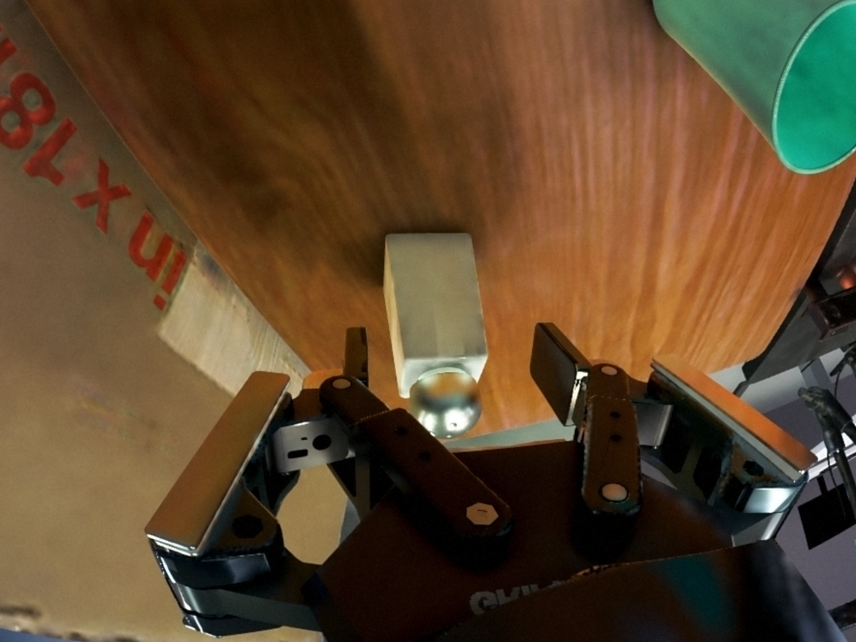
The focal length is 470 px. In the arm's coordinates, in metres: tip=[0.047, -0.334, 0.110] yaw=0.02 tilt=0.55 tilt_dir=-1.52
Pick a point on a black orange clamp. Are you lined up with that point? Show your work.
Black orange clamp: pixel (846, 309)
Going straight down, the gripper lands at: (434, 257)
Offset right in the picture ≈ 0.308 m
Offset up in the picture ≈ -0.024 m
Picture right, in the arm's axes = (cos(yaw), sin(yaw)) = (cos(0.02), sin(0.02)) = (1.000, 0.020)
Picture up, in the arm's axes = (-sin(yaw), cos(yaw)) = (-0.020, 1.000)
Move = offset right · picture right + offset up · picture up = 0.308 · (1.000, 0.020) + (-0.024) · (-0.020, 1.000) = (0.308, -0.018) m
Target = tip + move = (0.047, -0.334) + (0.308, -0.018) = (0.355, -0.352) m
Length of the move = √(0.308² + (-0.018)²) = 0.309 m
Lined up (within 0.02 m)? 0.309 ≥ 0.02, so no
